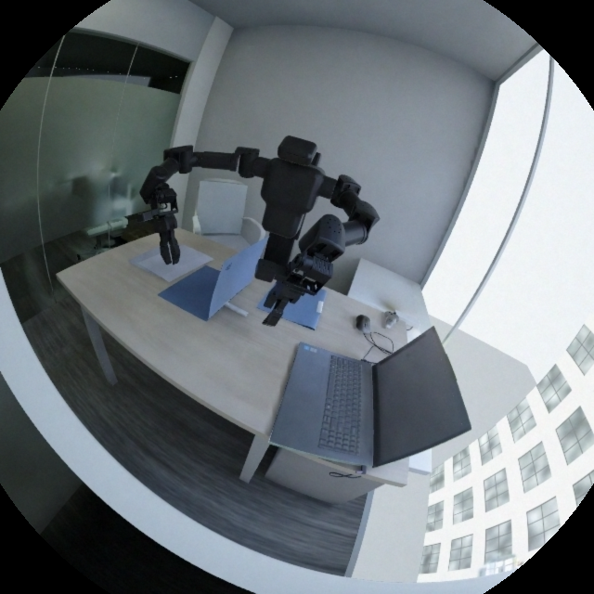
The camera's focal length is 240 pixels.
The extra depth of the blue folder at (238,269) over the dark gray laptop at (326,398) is 6.6 in.
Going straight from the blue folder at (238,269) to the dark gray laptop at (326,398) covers 18.7 in.
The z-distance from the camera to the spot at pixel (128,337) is 22.5 in.
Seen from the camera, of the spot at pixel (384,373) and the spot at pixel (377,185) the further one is the spot at pixel (377,185).
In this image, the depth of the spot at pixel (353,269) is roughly 82.4 in.
